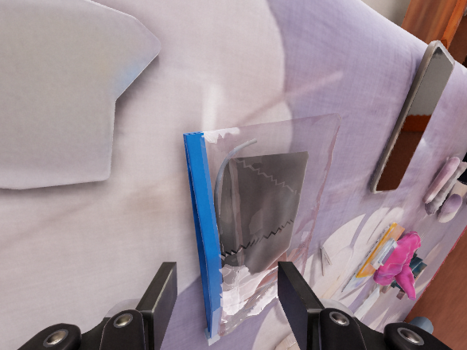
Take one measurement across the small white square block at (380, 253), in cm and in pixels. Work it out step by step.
Actual span ≈ 12.2 cm
Endpoints: (365, 276), (400, 226)
Span in the image = √((400 − 365)² + (276 − 226)²) = 61 px
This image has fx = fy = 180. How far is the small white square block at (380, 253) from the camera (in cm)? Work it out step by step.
Depth = focal length × actual span / span in the image = 180 × 12.2 / 61 = 36.0 cm
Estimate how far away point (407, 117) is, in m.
0.200
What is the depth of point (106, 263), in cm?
10.3
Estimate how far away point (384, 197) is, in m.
0.271
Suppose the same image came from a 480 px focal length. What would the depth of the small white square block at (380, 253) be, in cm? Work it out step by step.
Depth = focal length × actual span / span in the image = 480 × 12.2 / 61 = 96.0 cm
